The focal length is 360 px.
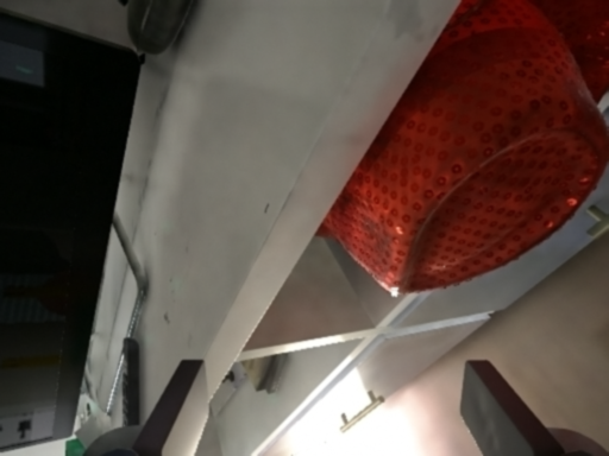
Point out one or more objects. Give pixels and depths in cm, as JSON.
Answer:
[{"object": "black remote control", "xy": [133, 377], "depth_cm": 45.4}]

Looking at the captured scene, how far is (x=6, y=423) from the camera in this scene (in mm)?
721

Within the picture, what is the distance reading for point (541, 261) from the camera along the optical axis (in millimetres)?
454

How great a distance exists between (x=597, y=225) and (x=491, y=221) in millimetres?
253

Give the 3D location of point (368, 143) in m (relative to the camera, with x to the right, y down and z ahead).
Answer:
(0.033, -0.044, 0.184)

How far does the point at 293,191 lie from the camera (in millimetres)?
187

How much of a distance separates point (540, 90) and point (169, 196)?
33.1 cm

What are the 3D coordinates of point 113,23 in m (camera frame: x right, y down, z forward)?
(-0.282, -0.303, 0.528)

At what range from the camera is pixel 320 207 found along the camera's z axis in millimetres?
206

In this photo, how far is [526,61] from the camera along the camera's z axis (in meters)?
0.17

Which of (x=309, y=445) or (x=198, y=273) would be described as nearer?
(x=198, y=273)

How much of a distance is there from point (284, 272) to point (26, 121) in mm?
312

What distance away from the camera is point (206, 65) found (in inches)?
11.68

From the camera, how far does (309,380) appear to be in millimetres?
502

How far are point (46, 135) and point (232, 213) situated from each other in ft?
0.85

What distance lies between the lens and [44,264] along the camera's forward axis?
18.83 inches

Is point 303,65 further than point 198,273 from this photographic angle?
No
